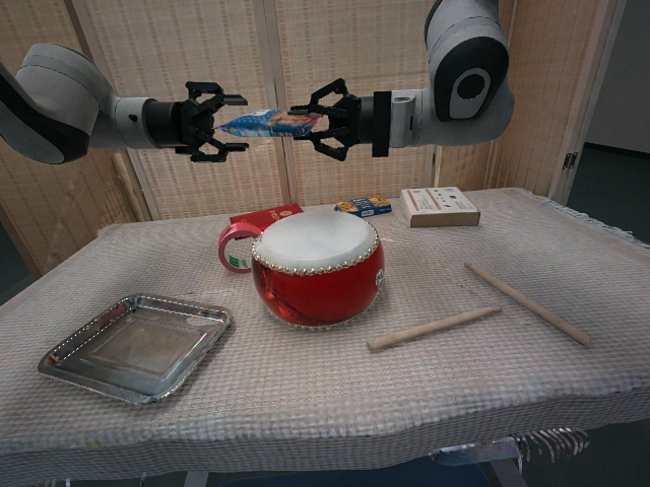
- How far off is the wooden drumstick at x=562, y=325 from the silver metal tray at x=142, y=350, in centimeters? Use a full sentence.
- distance from the silver metal tray at x=142, y=350 to the wooden drumstick at x=562, y=325 is roughly 65.0 cm
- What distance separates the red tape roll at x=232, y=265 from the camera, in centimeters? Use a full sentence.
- The red tape roll at x=232, y=265 lies at roughly 64.3 cm from the camera.
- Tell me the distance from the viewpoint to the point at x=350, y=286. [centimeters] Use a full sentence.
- The estimated depth of the point at x=350, y=286 from the camera is 44.5 cm.
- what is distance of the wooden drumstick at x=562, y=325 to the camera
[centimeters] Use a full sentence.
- From the viewpoint of this photo, the wooden drumstick at x=562, y=325 is 43.6 cm away.
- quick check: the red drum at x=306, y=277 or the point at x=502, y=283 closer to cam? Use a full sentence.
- In the depth comparison of the red drum at x=306, y=277 and the point at x=502, y=283, the closer one is the red drum at x=306, y=277.
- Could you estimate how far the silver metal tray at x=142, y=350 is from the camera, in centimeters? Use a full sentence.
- The estimated depth of the silver metal tray at x=142, y=350 from the camera is 47.4 cm.
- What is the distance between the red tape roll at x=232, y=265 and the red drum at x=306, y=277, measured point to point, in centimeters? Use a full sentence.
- The red tape roll at x=232, y=265 and the red drum at x=306, y=277 are 27.5 cm apart.
